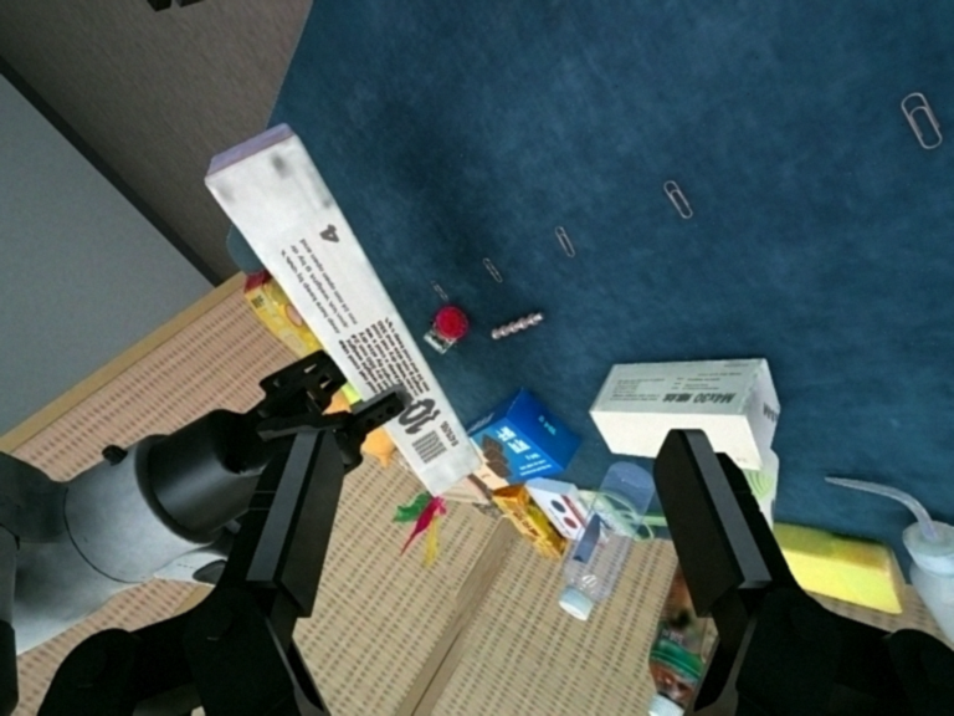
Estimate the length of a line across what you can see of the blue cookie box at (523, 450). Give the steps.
Actual span ≈ 10.9 cm
Opposite edges: (494, 406), (540, 476)
Span in the image = √((540 - 494)² + (476 - 406)²) = 84 px
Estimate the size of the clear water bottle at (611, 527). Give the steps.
Actual span ≈ 15.3 cm
Opposite edges: (581, 591), (640, 467)
Span in the image = √((640 - 581)² + (591 - 467)²) = 137 px
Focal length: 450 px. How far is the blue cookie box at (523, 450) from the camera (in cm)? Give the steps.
Depth = focal length × actual span / span in the image = 450 × 10.9 / 84 = 58.4 cm
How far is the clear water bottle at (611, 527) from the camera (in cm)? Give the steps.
Depth = focal length × actual span / span in the image = 450 × 15.3 / 137 = 50.3 cm
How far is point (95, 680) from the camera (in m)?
0.071
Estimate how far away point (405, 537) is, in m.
1.087
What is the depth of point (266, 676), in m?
0.072
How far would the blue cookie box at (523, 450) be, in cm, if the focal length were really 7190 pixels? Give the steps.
Depth = focal length × actual span / span in the image = 7190 × 10.9 / 84 = 933.0 cm
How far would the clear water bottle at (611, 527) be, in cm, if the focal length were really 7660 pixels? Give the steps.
Depth = focal length × actual span / span in the image = 7660 × 15.3 / 137 = 855.5 cm
